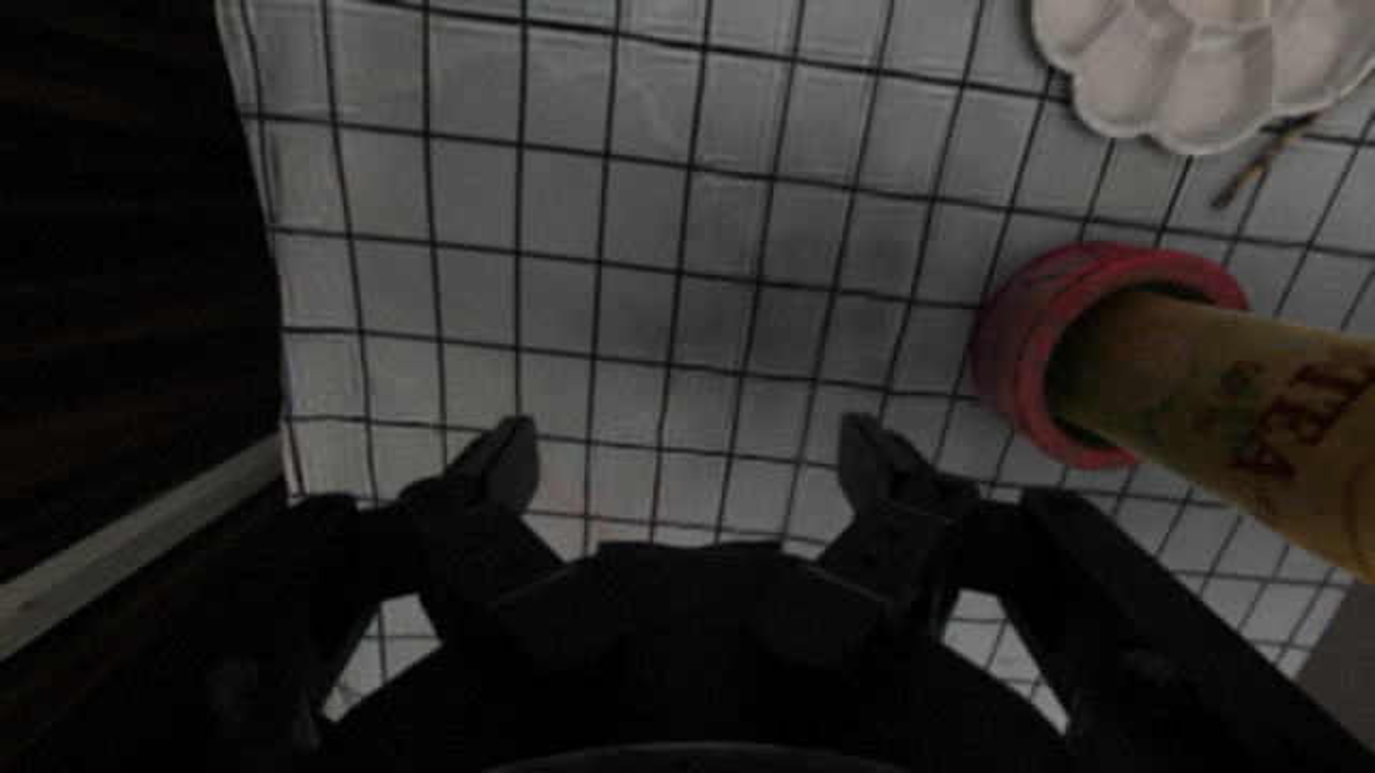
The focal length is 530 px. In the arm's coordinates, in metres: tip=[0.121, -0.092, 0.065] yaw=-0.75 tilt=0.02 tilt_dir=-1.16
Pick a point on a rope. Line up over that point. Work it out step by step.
Rope: pixel (1294, 132)
Spot straight below the gripper: (683, 335)
Gap right in the image ≈ 0.278 m
Gap up in the image ≈ 0.093 m
Image right, in the arm's axes = (cos(yaw), sin(yaw)) = (cos(-0.75), sin(-0.75)) = (0.732, -0.682)
Image up, in the arm's axes = (-sin(yaw), cos(yaw)) = (0.682, 0.732)
Move = gap right × image right + gap up × image up = 0.278 × (0.732, -0.682) + 0.093 × (0.682, 0.732) = (0.267, -0.122) m
New position = tip + move = (0.121, -0.092) + (0.267, -0.122) = (0.388, -0.214) m
Length of the move = √(0.267² + (-0.122)²) = 0.294 m
Lined up already (within 0.02 m)? 0.294 ≥ 0.02, so no
